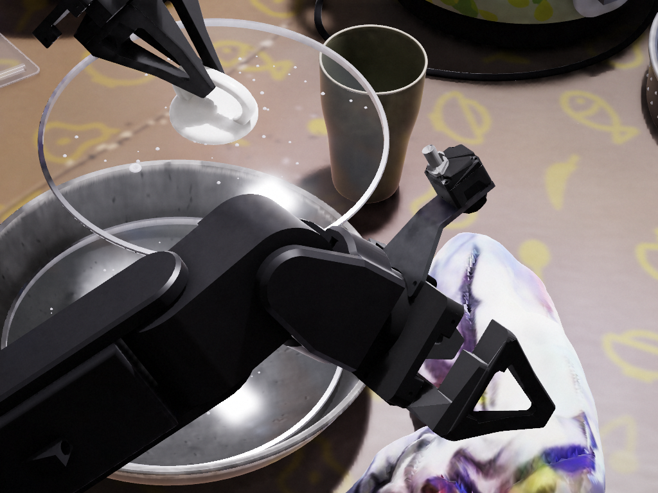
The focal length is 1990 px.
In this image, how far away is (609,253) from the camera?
4.702 ft

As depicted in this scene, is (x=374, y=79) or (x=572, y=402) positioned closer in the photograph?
(x=572, y=402)

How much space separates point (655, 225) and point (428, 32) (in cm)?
27.0

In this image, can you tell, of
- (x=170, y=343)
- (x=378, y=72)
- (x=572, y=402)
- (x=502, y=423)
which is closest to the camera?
(x=170, y=343)

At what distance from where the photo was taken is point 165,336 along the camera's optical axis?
1019 millimetres

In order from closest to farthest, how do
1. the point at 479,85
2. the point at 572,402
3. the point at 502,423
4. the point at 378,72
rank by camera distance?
the point at 502,423 < the point at 572,402 < the point at 378,72 < the point at 479,85

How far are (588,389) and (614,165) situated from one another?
0.312m

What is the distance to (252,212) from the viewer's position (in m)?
1.051

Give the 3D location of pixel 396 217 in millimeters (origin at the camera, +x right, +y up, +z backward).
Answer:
(49, 21, -1452)

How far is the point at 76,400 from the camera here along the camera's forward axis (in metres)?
1.023

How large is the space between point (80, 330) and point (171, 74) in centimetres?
25.7

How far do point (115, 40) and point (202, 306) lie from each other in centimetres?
27.0

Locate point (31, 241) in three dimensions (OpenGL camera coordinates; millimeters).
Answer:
(-203, 4, -1361)

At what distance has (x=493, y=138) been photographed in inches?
59.74

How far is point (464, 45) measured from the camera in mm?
1596

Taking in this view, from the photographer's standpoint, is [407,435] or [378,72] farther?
[378,72]

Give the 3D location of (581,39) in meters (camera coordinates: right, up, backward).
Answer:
(0.204, 0.167, -1.606)

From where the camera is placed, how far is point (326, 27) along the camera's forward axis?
1606 mm

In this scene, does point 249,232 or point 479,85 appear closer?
point 249,232

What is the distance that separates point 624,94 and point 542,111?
0.070m

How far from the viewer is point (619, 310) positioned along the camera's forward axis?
139.3 centimetres

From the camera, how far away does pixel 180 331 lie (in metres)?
1.020

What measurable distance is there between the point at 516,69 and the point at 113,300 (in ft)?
2.058
